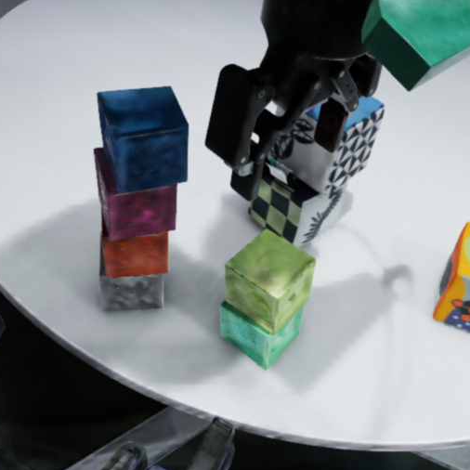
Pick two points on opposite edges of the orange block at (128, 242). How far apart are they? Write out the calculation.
True size ≈ 5.2 cm
Edge pixels: (102, 243), (168, 241)
Apparent size = √((168 − 102)² + (243 − 241)²) = 66 px
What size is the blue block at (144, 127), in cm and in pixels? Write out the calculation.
True size ≈ 7.5 cm
Edge pixels: (139, 88), (153, 187)
Apparent size = √((153 − 139)² + (187 − 88)²) = 100 px
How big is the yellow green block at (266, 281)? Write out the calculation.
True size ≈ 7.2 cm
Edge pixels: (243, 313), (293, 245)
Apparent size = √((293 − 243)² + (313 − 245)²) = 84 px
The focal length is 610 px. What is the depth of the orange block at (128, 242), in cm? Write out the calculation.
Depth = focal length × true size ÷ apparent size = 610 × 5.2 ÷ 66 = 48.1 cm
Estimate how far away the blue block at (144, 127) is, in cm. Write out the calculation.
Depth = focal length × true size ÷ apparent size = 610 × 7.5 ÷ 100 = 45.8 cm
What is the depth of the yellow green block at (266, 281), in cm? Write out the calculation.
Depth = focal length × true size ÷ apparent size = 610 × 7.2 ÷ 84 = 52.3 cm
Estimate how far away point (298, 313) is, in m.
0.551
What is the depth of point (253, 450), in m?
1.230
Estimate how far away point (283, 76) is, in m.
0.362
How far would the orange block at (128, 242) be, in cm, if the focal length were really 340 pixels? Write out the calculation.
Depth = focal length × true size ÷ apparent size = 340 × 5.2 ÷ 66 = 26.8 cm
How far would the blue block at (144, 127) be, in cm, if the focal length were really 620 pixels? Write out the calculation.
Depth = focal length × true size ÷ apparent size = 620 × 7.5 ÷ 100 = 46.5 cm
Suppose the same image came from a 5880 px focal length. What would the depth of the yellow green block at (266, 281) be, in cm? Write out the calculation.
Depth = focal length × true size ÷ apparent size = 5880 × 7.2 ÷ 84 = 504.0 cm
